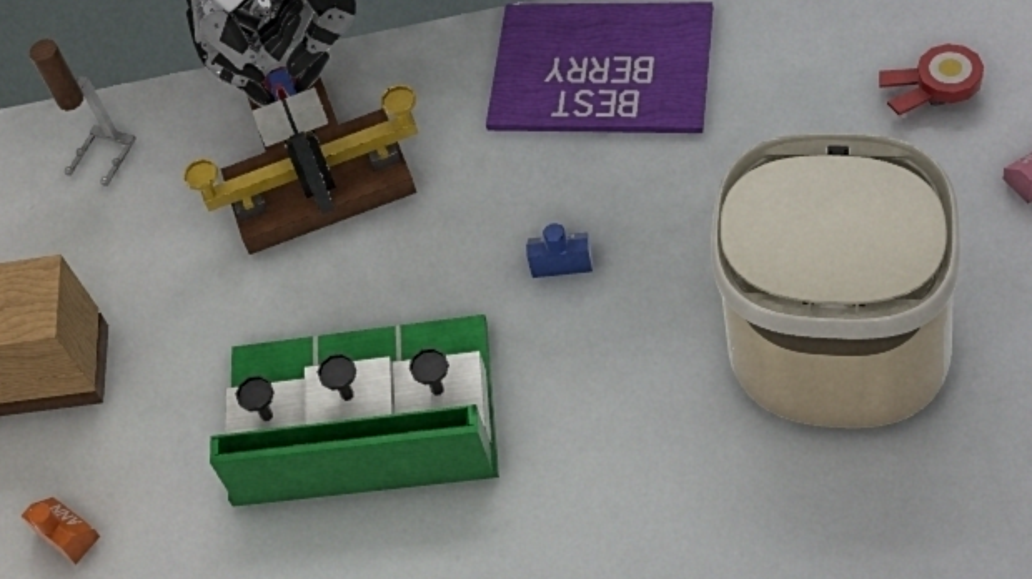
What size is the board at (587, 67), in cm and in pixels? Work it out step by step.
Real span ≈ 15.1 cm
Edge pixels: (494, 67), (708, 67)
Span in pixels = 708 − 494 = 214 px
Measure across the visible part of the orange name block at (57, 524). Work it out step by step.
Real span ≈ 4.9 cm
Edge pixels: (31, 504), (88, 549)
Span in pixels = √((88 − 31)² + (549 − 504)²) = 73 px
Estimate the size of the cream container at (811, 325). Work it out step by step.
Real span ≈ 17.5 cm
Edge pixels: (835, 133), (835, 427)
Span in pixels = 427 − 133 = 294 px
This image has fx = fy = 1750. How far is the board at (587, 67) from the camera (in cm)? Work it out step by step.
Depth = focal length × real span ÷ span in pixels = 1750 × 15.1 ÷ 214 = 123.5 cm
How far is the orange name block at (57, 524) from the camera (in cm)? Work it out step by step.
Depth = focal length × real span ÷ span in pixels = 1750 × 4.9 ÷ 73 = 117.5 cm
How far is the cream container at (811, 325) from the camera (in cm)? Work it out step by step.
Depth = focal length × real span ÷ span in pixels = 1750 × 17.5 ÷ 294 = 104.2 cm
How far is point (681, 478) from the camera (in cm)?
105.6
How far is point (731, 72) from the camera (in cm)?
122.3
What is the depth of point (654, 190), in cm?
118.2
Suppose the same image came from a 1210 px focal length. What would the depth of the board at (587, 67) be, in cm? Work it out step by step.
Depth = focal length × real span ÷ span in pixels = 1210 × 15.1 ÷ 214 = 85.4 cm
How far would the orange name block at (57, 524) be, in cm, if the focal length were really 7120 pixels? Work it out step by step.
Depth = focal length × real span ÷ span in pixels = 7120 × 4.9 ÷ 73 = 477.9 cm
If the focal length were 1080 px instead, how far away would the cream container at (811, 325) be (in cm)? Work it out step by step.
Depth = focal length × real span ÷ span in pixels = 1080 × 17.5 ÷ 294 = 64.3 cm
